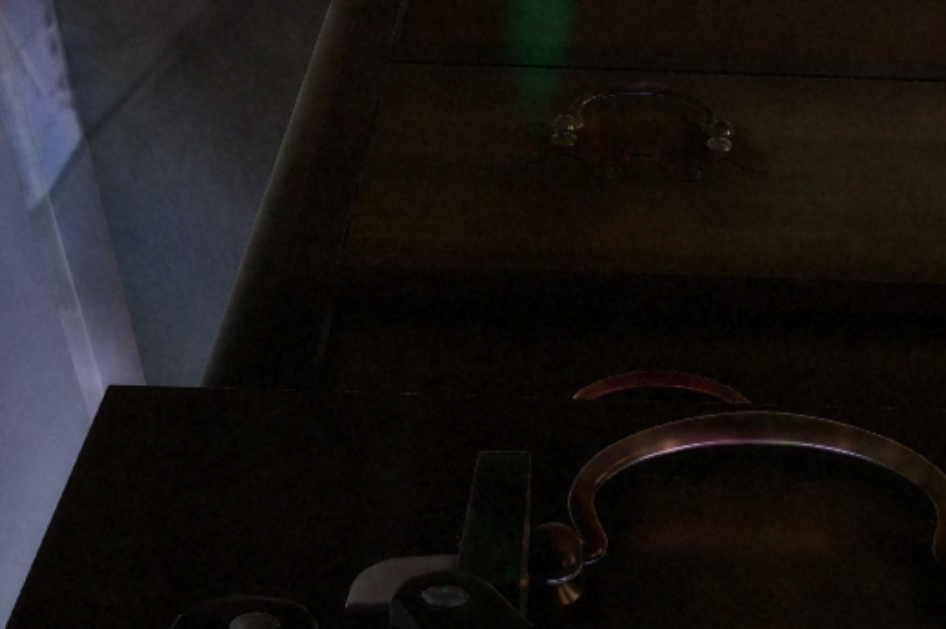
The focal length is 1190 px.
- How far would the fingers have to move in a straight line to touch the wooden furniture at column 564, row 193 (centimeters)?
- 29.4 cm.
